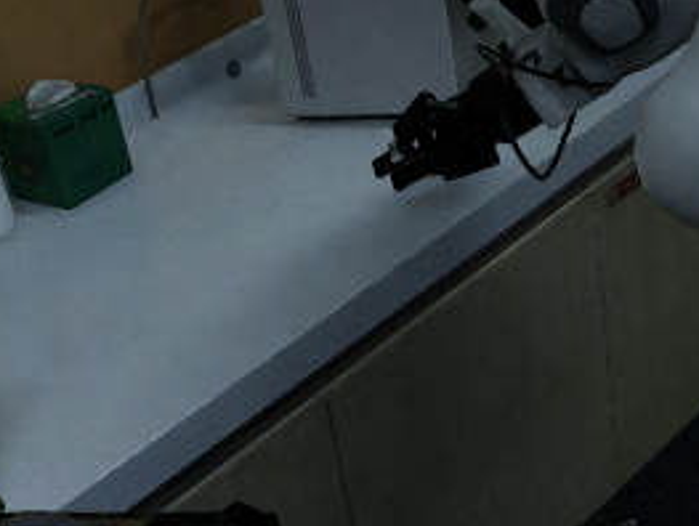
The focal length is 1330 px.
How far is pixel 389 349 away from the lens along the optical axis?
4.552 feet

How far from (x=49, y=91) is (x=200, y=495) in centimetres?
61.1

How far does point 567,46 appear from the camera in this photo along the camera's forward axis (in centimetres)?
123.3

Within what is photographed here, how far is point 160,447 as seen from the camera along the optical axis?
114.4 cm

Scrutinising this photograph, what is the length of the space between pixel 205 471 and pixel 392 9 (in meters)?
0.623

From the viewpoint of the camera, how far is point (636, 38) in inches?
46.91

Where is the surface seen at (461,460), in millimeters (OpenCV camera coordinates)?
(125, 224, 1523)

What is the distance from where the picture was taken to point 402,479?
56.95 inches

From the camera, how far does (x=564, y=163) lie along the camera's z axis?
1.530m

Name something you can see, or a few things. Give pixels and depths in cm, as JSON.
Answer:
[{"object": "green tissue box", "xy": [75, 128], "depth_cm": 158.8}]

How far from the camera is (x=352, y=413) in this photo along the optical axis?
1.357m

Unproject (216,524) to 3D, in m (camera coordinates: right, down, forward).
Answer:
(-0.079, 0.156, 0.783)

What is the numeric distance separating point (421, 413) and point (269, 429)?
21.3 centimetres

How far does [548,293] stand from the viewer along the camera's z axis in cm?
158.6
